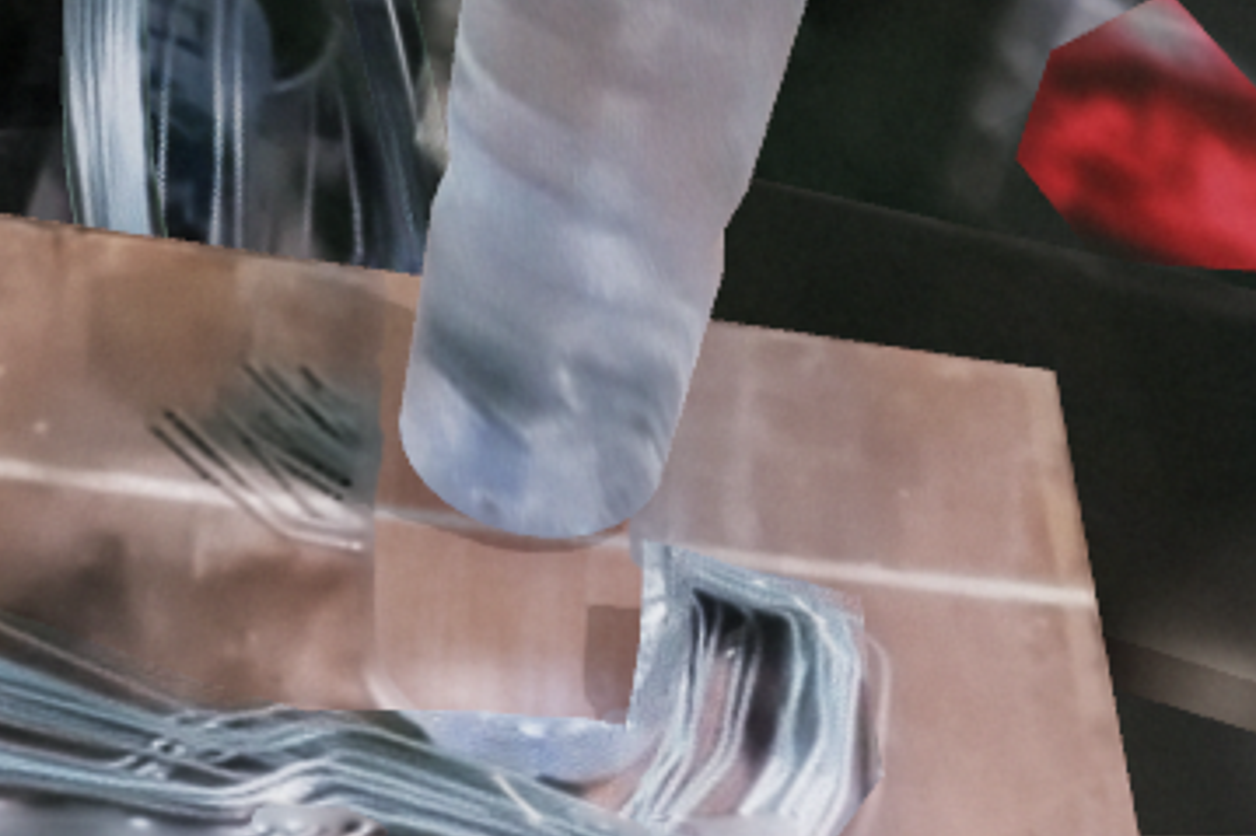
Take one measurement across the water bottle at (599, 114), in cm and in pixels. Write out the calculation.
True span ≈ 6.8 cm
Opposite edges: (447, 93), (762, 138)
Span in the image = √((762 - 447)² + (138 - 93)²) = 318 px
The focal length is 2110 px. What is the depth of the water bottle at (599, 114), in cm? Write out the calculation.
Distance from the camera = focal length · true span / span in the image = 2110 · 6.8 / 318 = 45.1 cm
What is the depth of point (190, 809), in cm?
45.7
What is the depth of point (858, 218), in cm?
106.4
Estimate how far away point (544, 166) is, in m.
0.44
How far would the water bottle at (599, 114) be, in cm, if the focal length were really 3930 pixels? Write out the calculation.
Distance from the camera = focal length · true span / span in the image = 3930 · 6.8 / 318 = 84.0 cm
